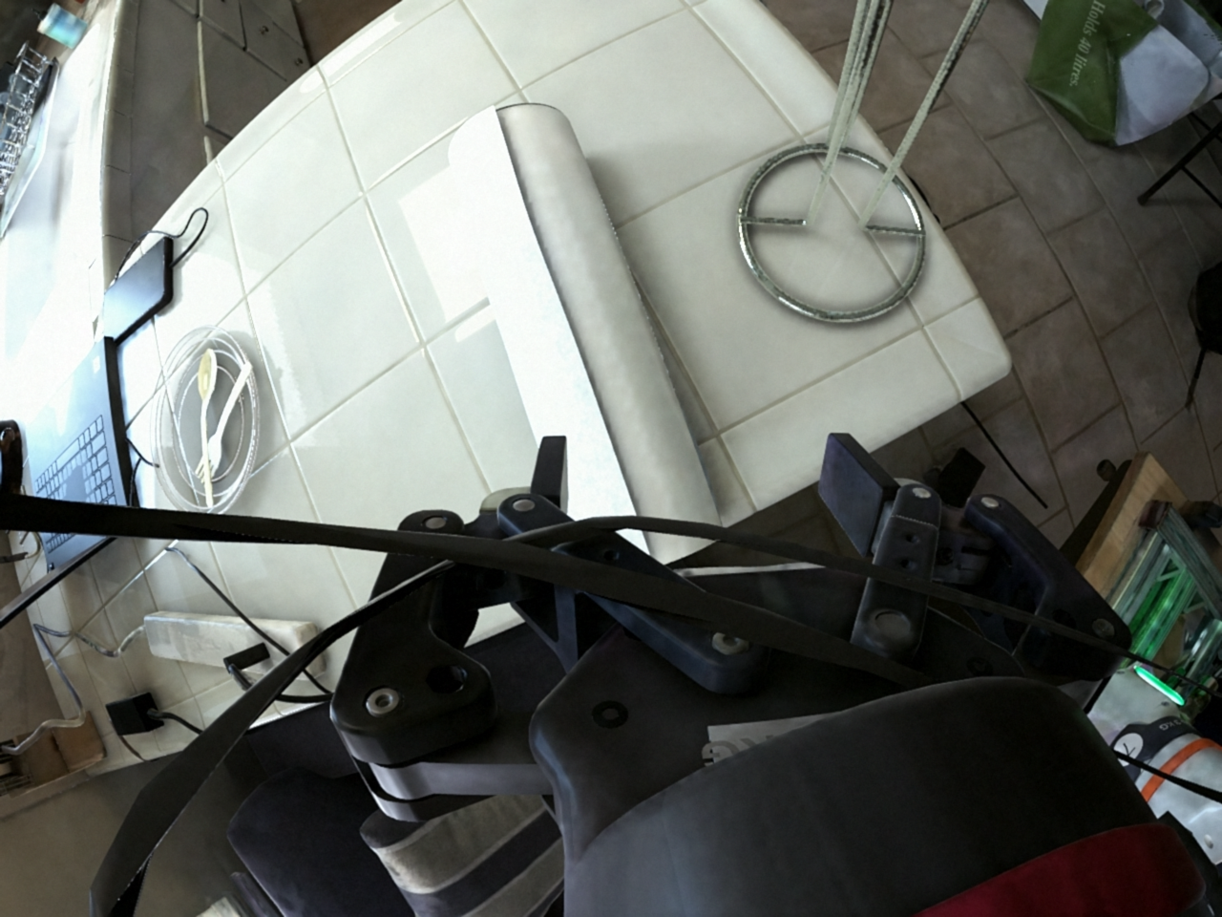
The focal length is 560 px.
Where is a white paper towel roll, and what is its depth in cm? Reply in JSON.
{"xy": [616, 421], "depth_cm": 27.7}
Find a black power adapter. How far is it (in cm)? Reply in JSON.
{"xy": [123, 712], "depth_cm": 45.8}
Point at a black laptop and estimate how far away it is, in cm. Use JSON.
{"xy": [89, 422], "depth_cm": 46.2}
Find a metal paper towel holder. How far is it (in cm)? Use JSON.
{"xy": [848, 116], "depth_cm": 19.3}
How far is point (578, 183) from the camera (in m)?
0.296
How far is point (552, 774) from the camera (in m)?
0.066
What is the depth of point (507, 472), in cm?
37.4
